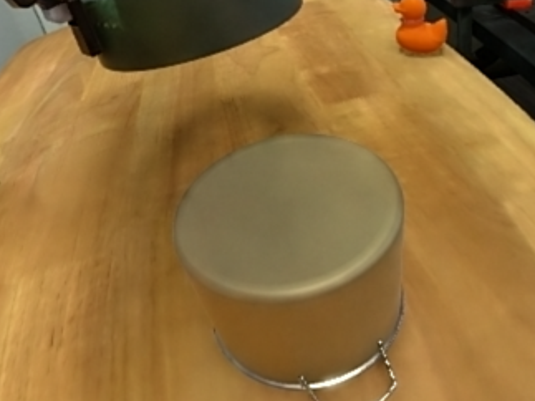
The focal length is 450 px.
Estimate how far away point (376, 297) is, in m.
0.155
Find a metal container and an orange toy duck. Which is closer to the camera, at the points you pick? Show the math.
Metal container: pixel (308, 254), depth ~ 14.9 cm
Orange toy duck: pixel (414, 25), depth ~ 36.3 cm
Depths: 14.9 < 36.3
Answer: metal container
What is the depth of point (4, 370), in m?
0.221
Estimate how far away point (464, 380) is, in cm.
16.7
